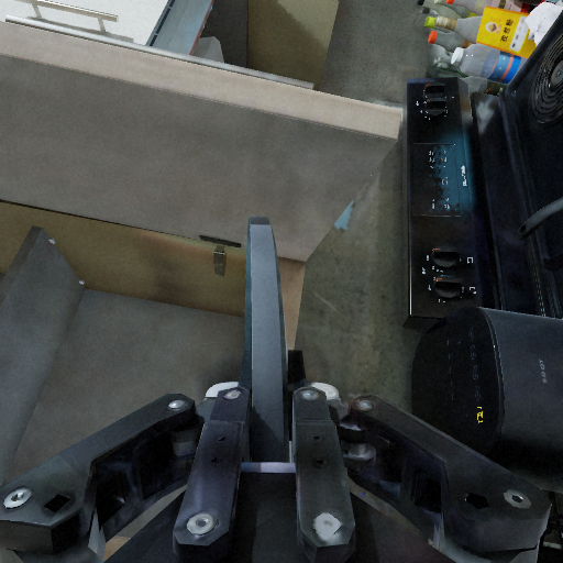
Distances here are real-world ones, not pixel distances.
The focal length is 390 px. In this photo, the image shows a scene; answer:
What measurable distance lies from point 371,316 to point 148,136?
712mm

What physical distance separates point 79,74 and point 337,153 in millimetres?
151

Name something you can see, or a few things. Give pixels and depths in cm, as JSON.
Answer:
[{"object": "round kitchenware", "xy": [274, 379], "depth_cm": 14.5}, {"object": "wooden cabinet door", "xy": [97, 108], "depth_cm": 24.8}]

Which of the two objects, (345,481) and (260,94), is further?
(260,94)

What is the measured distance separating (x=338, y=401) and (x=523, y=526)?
65 mm

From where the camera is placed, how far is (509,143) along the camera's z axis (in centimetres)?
103.9

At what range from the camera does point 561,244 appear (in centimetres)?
81.5

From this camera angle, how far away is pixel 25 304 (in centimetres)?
63.4

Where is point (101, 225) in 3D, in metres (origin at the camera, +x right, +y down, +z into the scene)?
(-0.278, -0.086, 0.609)

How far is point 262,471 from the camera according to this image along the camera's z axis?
0.343ft

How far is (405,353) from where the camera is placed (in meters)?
0.87

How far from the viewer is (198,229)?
20.98 inches

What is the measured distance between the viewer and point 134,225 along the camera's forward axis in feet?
1.96

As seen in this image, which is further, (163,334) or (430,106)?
(430,106)

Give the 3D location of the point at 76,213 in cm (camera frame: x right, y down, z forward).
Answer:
(-30.7, -10.1, 59.1)

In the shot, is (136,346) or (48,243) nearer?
(48,243)

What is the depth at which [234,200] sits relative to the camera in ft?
1.24

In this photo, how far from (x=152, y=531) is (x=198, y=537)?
1.7cm
